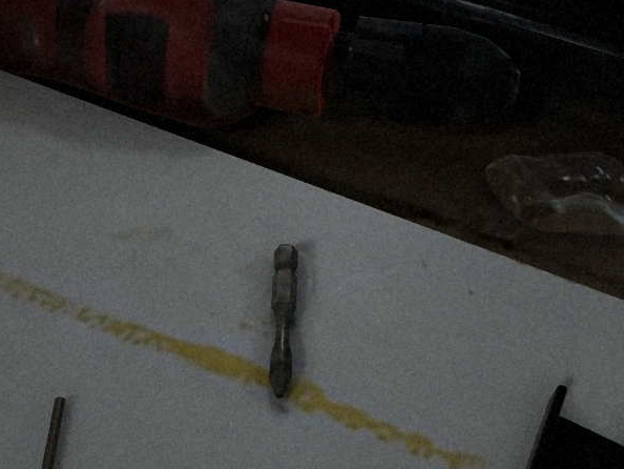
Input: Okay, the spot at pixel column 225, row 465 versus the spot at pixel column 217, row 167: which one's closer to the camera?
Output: the spot at pixel column 225, row 465
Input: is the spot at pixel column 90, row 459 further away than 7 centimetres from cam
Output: yes
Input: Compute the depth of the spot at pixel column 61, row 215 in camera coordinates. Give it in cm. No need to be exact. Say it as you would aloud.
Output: twenty-one centimetres
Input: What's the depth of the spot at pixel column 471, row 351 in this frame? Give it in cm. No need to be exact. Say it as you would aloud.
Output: seventeen centimetres
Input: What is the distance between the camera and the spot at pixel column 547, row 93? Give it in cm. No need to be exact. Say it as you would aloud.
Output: twenty-eight centimetres
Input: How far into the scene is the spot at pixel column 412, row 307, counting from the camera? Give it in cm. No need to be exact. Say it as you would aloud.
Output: eighteen centimetres
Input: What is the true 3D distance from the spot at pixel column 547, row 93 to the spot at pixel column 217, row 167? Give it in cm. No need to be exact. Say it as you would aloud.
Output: fifteen centimetres
